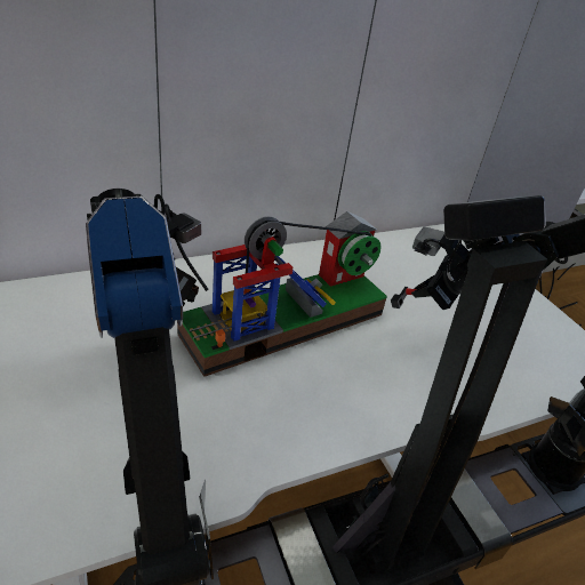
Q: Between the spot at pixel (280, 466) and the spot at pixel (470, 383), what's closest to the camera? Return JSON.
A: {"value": "spot at pixel (470, 383)"}
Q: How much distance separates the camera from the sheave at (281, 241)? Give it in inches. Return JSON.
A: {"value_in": 33.5}
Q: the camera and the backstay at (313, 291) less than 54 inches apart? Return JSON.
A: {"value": true}
